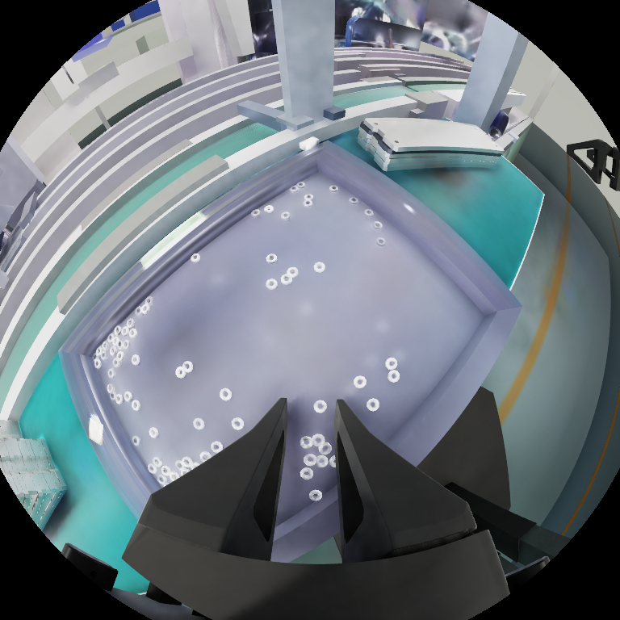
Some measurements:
Question: Is it the grey metal plate at pixel column 421, row 136 or the blue-grey tray at pixel column 435, row 312 that's farther from the camera?
Answer: the grey metal plate

Question: What's the range from the camera to the notched rectangular plate at pixel column 366, row 129 (cm)?
Answer: around 16.3 cm

Question: Estimate how far from the lens the spot at column 176, row 243 is. I need it in cm.
Answer: around 13.4 cm

Question: If I drew a straight line from the notched rectangular plate at pixel column 366, row 129 to the blue-grey tray at pixel column 435, row 312, how long would it be (cm)?
Answer: around 16.3 cm

Question: Identify the one closer to the camera: the spot at column 431, row 163 or the spot at column 174, row 323.
Answer: the spot at column 174, row 323

Question: Looking at this photo, what's the depth of the spot at column 306, row 203 (cm)?
Answer: around 15.3 cm

Question: Please identify which of the spot at column 423, row 259 and the spot at column 437, row 395 is nearest the camera.
Answer: the spot at column 437, row 395

Question: Tell me the distance from the viewpoint to the spot at column 494, row 353. I need it in cm.
Answer: around 11.0 cm

